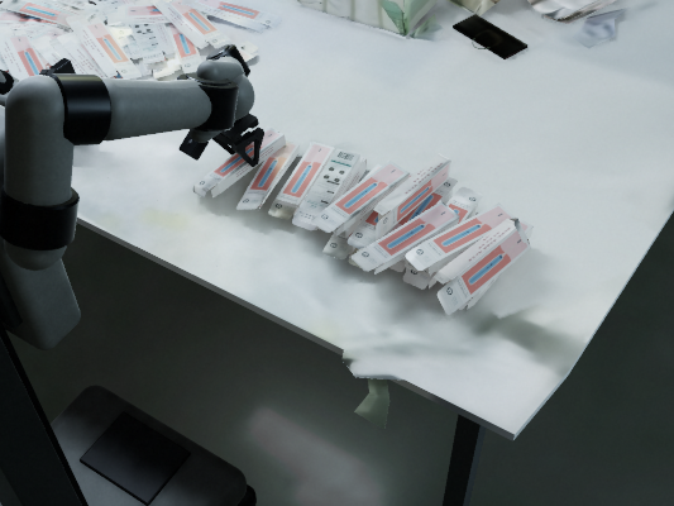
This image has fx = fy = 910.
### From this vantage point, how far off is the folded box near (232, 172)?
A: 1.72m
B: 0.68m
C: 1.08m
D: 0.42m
A

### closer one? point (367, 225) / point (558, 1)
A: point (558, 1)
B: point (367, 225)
B

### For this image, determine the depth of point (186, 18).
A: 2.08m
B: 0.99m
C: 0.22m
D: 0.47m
A

